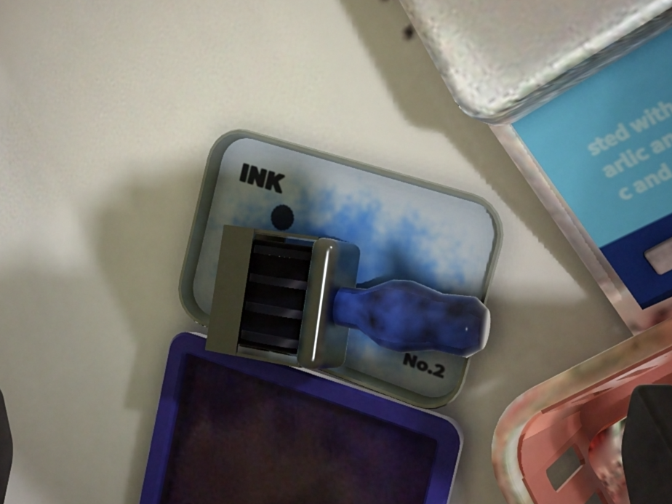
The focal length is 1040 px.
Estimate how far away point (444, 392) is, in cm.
32.6
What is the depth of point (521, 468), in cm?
26.7
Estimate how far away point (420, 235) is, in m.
0.33
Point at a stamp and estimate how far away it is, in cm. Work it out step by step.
Location: (270, 283)
Opposite edges: (214, 288), (489, 329)
Span in pixels = sqrt((489 - 214)^2 + (329 - 288)^2) = 278 px
Actual span ≈ 8.7 cm
Distance = focal length * actual span / span in pixels = 1040 * 8.7 / 278 = 32.5 cm
